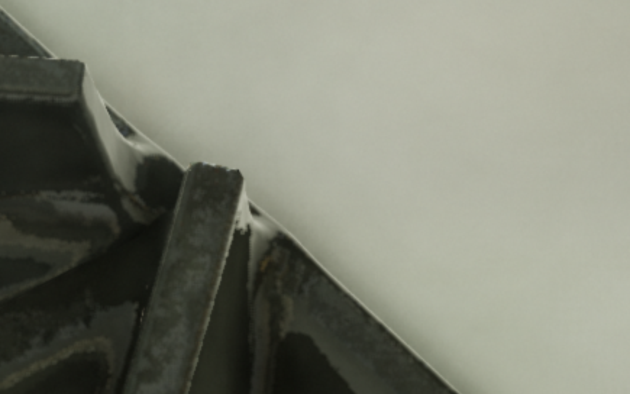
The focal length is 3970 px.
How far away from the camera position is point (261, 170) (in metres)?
0.488

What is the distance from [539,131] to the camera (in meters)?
0.497

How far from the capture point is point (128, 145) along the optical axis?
474 millimetres

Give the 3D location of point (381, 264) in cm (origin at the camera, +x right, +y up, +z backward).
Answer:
(0.8, -0.8, -47.7)

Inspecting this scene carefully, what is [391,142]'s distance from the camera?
493 mm

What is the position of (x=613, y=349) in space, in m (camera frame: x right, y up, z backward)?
(0.035, -0.018, -0.469)

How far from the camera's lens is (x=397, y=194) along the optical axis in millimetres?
486

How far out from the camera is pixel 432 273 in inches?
18.76

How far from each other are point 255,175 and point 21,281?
3.9 centimetres

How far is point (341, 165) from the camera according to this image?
49.0 cm

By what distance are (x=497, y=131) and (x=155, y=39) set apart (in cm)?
4.5

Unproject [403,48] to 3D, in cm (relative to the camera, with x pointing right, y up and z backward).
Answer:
(1.1, 1.9, -50.7)

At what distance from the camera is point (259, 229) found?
1.527 feet

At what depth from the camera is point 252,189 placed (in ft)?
1.593

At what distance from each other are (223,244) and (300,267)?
25 millimetres
